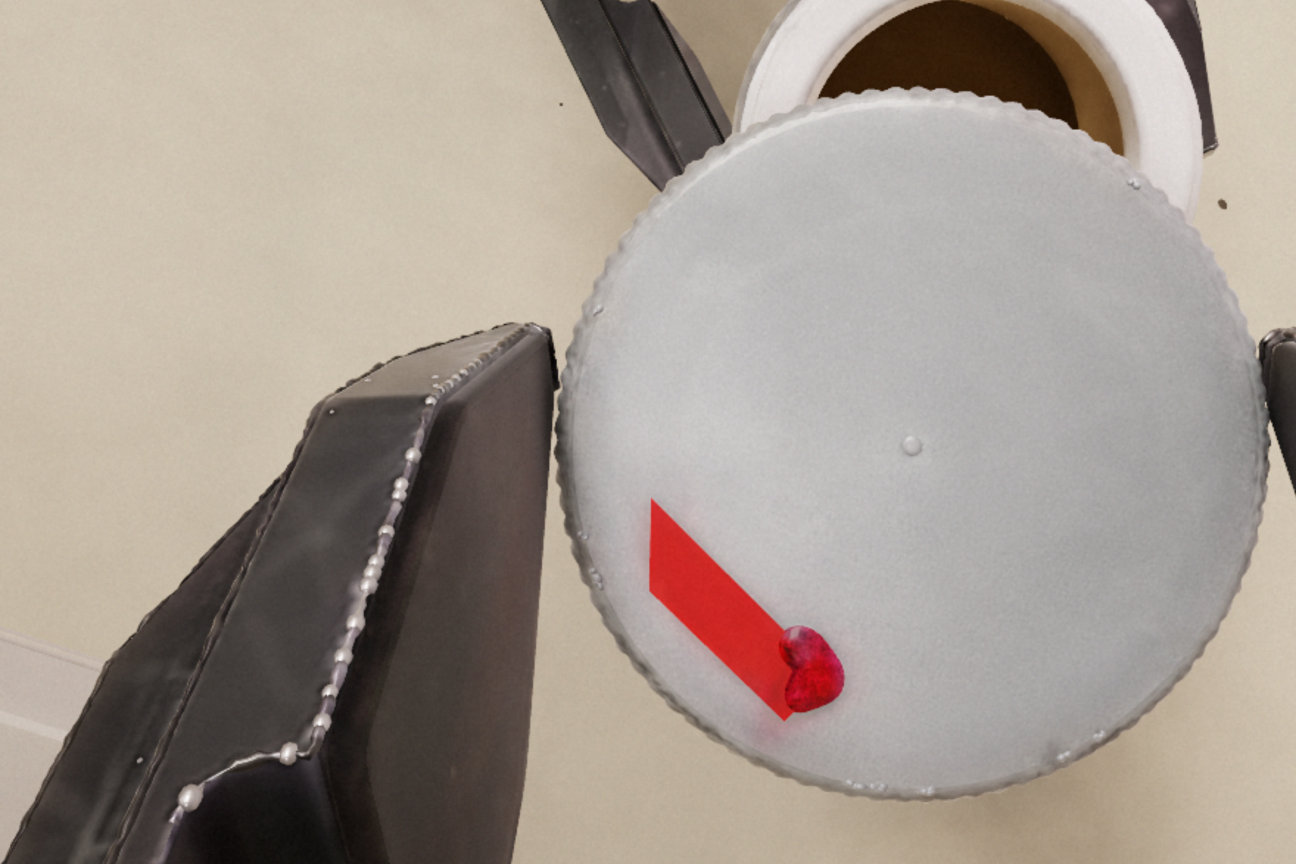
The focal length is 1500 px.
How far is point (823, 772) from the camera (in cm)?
10.3
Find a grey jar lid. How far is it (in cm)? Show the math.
Position in the image: (900, 505)
Endpoints: (660, 696), (1164, 192)
Span in pixels = √((1164 − 660)² + (696 − 192)²) = 713 px
Physical span ≈ 4.9 cm
Distance from the camera = focal length × physical span / span in pixels = 1500 × 4.9 / 713 = 10.3 cm
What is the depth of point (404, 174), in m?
0.275
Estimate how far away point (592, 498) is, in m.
0.104
